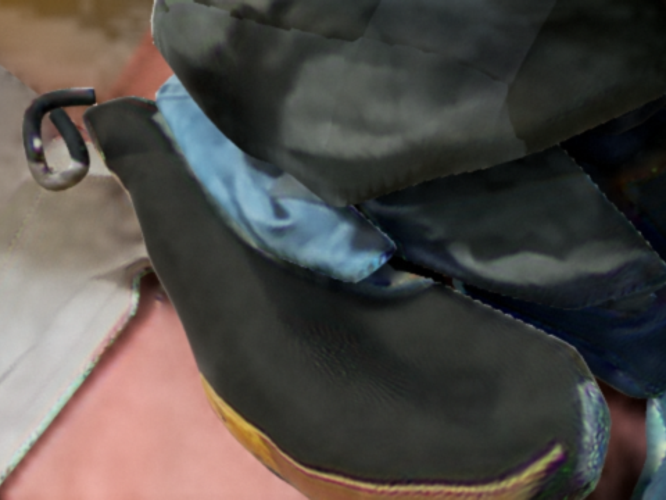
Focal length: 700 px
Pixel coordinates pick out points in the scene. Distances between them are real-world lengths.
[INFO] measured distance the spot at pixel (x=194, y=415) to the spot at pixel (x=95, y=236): 93 millimeters
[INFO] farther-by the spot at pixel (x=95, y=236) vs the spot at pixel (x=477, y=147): 106 millimeters
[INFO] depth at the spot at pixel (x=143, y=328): 312 millimeters
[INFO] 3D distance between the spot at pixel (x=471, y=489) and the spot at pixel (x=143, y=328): 163 millimeters
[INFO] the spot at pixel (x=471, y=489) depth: 221 millimeters
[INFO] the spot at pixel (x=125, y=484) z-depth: 283 millimeters
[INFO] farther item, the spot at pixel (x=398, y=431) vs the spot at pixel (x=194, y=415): The spot at pixel (x=194, y=415)
